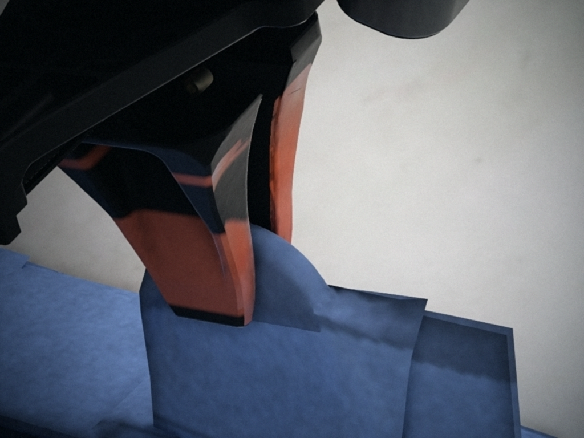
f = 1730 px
The depth of pixel 24,79 is 36 cm.
In this image, the depth of pixel 161,62 is roughly 36 cm.
Pixel 7,263 and pixel 287,231 differ in depth, and the closer of them is pixel 287,231.
Along the camera's viewing axis, pixel 85,73 is 36 cm out.
Going straight from pixel 273,9 to pixel 7,263 covers 22 cm.
The camera is separated from pixel 273,9 by 37 cm.
The z-distance from the camera to pixel 126,195 is 42 cm.
The segment joining pixel 85,73 and pixel 126,195 has a length of 7 cm.
